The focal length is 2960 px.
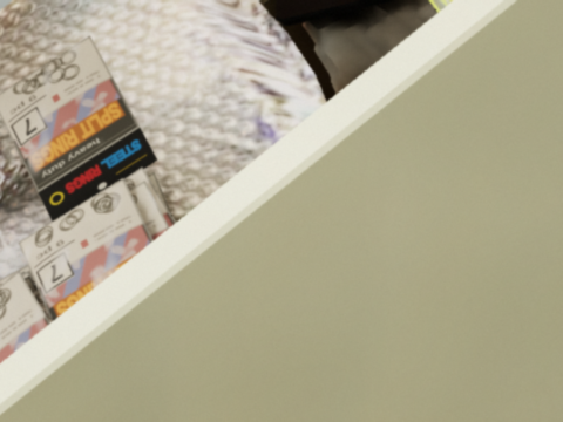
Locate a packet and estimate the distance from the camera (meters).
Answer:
(141, 172), 1.626 meters

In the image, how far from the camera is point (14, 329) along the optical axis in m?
1.58

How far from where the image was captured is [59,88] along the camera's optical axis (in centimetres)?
169.6

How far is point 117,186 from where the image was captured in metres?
1.62

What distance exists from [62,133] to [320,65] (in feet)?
1.32

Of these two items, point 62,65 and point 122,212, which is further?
point 62,65

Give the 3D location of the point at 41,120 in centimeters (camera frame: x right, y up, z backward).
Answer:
(-13.7, 5.2, -168.9)

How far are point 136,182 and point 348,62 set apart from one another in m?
0.35

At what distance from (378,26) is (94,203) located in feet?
1.29

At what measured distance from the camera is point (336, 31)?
6.442 ft

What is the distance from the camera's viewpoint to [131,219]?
1.60m

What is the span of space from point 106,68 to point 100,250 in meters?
0.14

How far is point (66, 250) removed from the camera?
1.60 metres

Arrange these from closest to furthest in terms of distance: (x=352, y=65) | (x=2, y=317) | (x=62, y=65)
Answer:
(x=2, y=317) < (x=62, y=65) < (x=352, y=65)

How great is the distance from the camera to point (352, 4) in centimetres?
194.4

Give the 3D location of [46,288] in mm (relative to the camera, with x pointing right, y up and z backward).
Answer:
(-126, -42, -1594)

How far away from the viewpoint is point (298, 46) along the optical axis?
6.642ft

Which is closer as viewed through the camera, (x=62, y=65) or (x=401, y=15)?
(x=62, y=65)
